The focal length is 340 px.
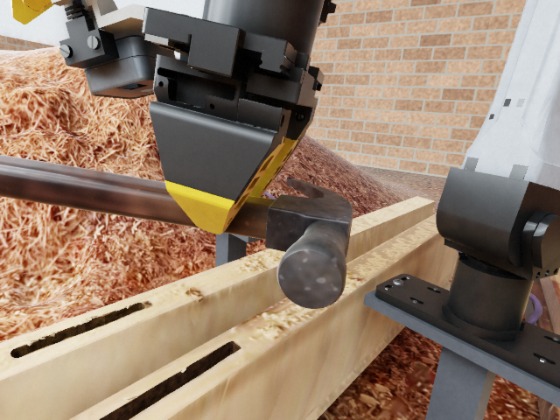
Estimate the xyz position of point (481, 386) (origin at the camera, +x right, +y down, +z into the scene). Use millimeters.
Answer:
(189, 165, 318)

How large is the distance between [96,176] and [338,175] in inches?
47.91

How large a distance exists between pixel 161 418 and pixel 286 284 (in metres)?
0.161

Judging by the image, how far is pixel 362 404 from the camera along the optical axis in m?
0.483

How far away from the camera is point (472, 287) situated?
0.999 ft

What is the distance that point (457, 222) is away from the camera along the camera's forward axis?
293 millimetres

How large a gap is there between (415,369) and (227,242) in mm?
385

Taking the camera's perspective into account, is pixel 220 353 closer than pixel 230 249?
Yes

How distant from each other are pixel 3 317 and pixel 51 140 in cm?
38.8

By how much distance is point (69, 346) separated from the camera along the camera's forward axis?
0.280m

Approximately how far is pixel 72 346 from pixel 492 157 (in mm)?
377

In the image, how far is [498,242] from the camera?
0.263 metres

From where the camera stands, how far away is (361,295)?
0.413 m

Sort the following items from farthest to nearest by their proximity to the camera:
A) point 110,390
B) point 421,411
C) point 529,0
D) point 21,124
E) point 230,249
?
point 21,124, point 230,249, point 421,411, point 110,390, point 529,0

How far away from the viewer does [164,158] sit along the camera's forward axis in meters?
0.158

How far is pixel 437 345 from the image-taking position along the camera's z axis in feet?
2.065

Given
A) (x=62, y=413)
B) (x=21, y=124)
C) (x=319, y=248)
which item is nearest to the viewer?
(x=319, y=248)

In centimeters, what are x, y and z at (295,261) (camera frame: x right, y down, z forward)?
(0.6, 2.0, 13.2)

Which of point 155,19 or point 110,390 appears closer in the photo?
point 155,19

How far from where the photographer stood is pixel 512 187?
256mm

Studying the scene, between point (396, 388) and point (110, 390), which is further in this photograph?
point (396, 388)

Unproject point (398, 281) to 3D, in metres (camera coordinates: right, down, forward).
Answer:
(0.136, 0.082, 0.391)

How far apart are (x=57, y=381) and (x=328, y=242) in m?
0.274
